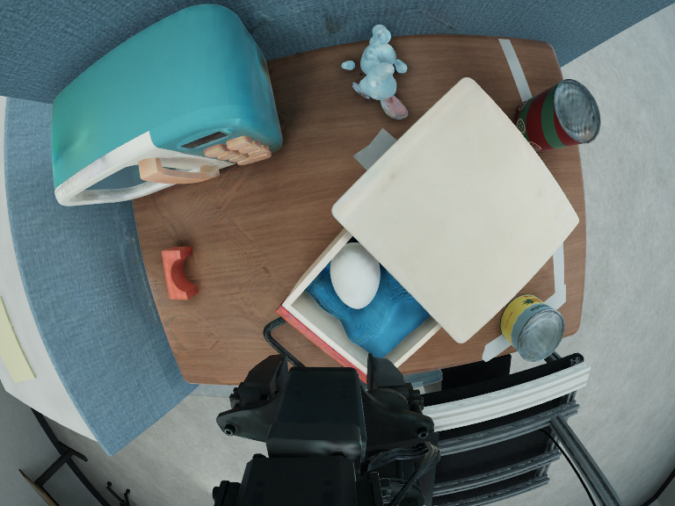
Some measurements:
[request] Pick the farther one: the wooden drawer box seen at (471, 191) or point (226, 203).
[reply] point (226, 203)
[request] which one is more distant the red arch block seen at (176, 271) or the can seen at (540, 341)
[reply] red arch block
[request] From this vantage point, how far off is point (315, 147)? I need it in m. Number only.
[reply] 0.289
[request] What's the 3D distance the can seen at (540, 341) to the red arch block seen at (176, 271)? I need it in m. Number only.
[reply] 0.428
